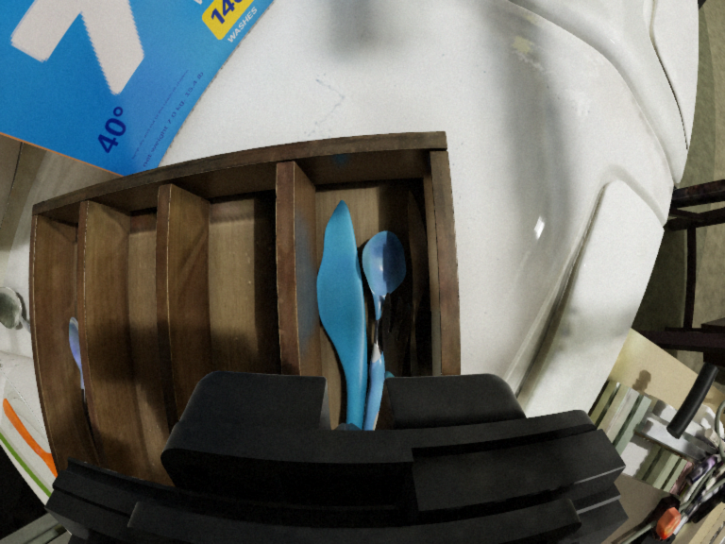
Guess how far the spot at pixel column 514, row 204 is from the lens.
About 188 millimetres.

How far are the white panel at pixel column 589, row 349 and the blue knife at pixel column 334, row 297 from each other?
About 192 millimetres, straight-line.

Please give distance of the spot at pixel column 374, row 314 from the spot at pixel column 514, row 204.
It's about 103 millimetres.

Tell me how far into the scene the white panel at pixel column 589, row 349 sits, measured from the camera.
I'd estimate 216 millimetres.

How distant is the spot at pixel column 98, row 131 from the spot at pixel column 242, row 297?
Around 133 millimetres, point to point.

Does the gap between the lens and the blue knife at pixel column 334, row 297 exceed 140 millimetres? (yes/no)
yes

